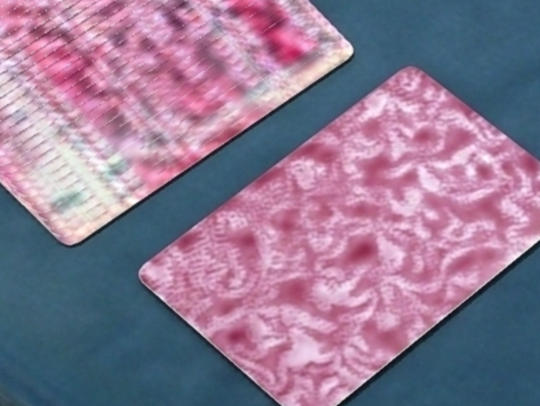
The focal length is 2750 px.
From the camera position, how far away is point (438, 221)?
0.61 m

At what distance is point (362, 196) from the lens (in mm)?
619

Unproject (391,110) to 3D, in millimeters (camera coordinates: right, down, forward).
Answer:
(28, -21, 634)

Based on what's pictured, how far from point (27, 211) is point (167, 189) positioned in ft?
0.11

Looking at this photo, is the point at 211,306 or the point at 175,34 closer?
the point at 211,306

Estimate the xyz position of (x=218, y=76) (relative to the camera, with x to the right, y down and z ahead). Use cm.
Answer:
(-1.2, -3.0, 64.1)

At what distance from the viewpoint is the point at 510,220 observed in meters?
0.61

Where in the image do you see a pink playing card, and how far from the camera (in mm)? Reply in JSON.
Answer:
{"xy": [385, 228], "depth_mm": 614}

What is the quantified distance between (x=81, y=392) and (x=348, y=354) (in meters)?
0.06

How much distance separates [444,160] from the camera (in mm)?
625

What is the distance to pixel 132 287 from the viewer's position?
60.9cm

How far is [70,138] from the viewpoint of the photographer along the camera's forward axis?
631 millimetres

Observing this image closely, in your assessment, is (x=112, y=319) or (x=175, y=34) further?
(x=175, y=34)

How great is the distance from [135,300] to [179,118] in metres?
0.05

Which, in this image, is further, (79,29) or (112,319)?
(79,29)

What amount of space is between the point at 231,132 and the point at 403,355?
0.07 meters

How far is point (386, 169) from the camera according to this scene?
624mm

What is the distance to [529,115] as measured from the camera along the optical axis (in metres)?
0.63
